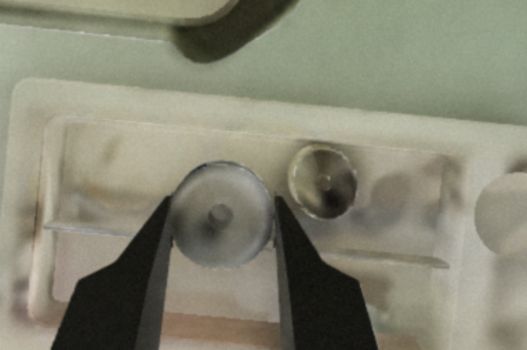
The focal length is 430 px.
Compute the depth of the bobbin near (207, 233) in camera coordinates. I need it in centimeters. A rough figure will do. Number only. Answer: 10
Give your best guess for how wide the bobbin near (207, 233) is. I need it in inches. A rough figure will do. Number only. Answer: 1
